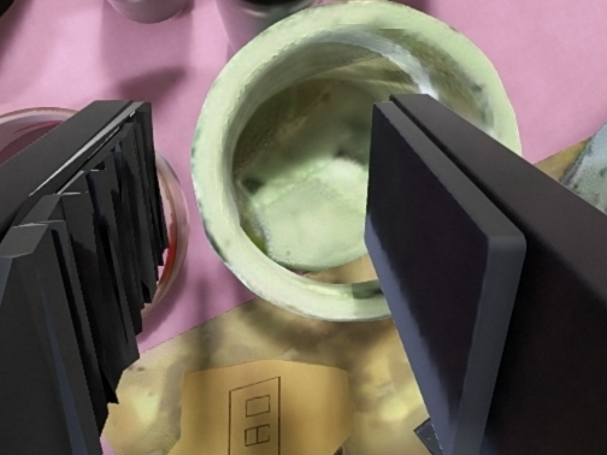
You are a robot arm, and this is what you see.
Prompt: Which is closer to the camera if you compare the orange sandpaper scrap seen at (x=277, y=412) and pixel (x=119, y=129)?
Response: pixel (x=119, y=129)

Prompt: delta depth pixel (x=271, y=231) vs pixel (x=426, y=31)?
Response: 69 mm

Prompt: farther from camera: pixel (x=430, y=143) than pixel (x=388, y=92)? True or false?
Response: false

